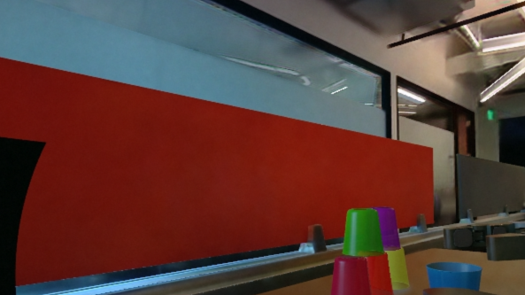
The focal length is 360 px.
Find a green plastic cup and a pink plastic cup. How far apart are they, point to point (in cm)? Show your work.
Green plastic cup: pixel (363, 236), depth: about 65.6 cm
Pink plastic cup: pixel (356, 283), depth: about 62.4 cm
Offset across the image: about 8.0 cm
Depth offset = 65.6 - 62.4 = 3.2 cm
Distance = sqrt(offset across the image^2 + depth offset^2) = sqrt(8.0^2 + 3.2^2) = 8.6 cm
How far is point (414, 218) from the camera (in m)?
1.38
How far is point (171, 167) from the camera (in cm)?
66.4
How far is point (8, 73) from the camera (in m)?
0.49
